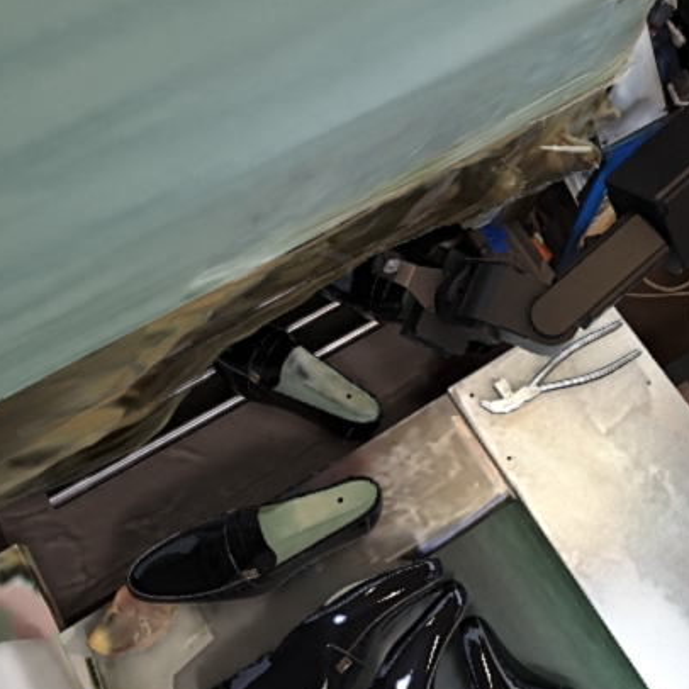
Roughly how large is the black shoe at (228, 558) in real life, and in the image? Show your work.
Physical size ≈ 26.4 cm
Opposite edges: (129, 592), (383, 507)
Size in pixels = √((383 - 129)² + (592 - 507)²) = 268 px
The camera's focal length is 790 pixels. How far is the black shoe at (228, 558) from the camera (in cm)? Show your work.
Distance from the camera = focal length · physical size / size in pixels = 790 · 26.4 / 268 = 77.8 cm
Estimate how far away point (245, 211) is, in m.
0.544
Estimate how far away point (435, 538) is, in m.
0.863
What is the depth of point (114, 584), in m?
0.902
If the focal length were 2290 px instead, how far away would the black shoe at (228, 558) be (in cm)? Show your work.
Distance from the camera = focal length · physical size / size in pixels = 2290 · 26.4 / 268 = 225.6 cm
